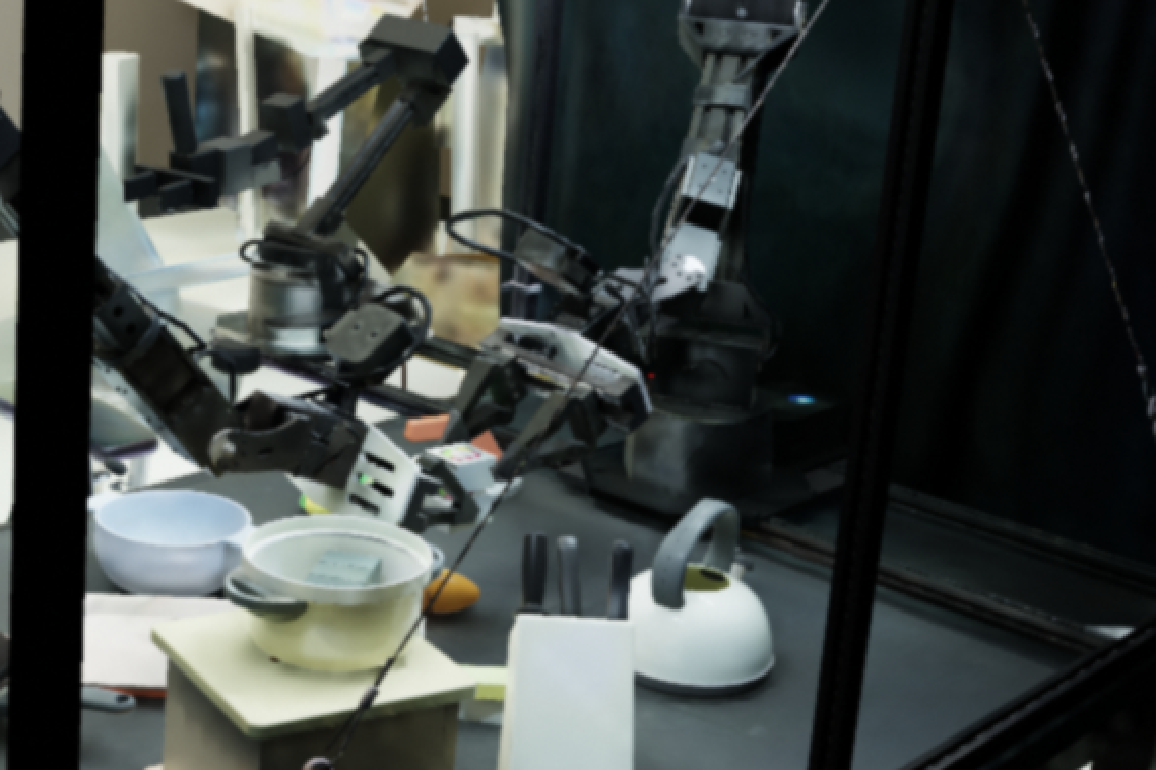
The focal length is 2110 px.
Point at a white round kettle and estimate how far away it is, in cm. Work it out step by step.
Location: (693, 628)
Endpoints: (688, 512), (706, 698)
Size in pixels = √((706 − 688)² + (698 − 512)²) = 187 px
Real size ≈ 13.3 cm
Depth = focal length × real size / size in pixels = 2110 × 13.3 / 187 = 150.1 cm
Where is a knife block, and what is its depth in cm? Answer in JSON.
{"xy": [571, 693], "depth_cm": 127.5}
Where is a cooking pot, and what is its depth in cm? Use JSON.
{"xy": [289, 620], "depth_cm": 124.1}
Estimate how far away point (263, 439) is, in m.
1.359
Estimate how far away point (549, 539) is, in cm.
179.1
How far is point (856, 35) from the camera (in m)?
1.989
